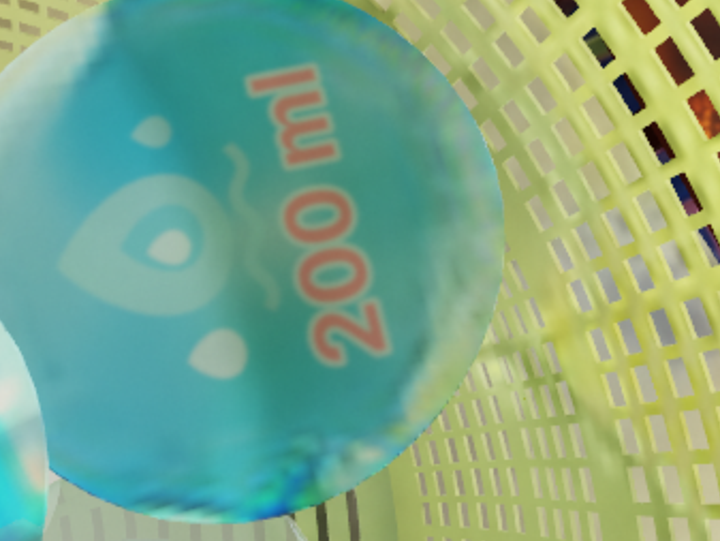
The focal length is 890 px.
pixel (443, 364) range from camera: 11.3 centimetres
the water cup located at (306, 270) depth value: 11.3 centimetres
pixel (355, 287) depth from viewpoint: 11.4 centimetres
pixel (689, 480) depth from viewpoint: 12.3 centimetres
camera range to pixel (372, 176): 11.7 centimetres
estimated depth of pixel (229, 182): 11.4 centimetres
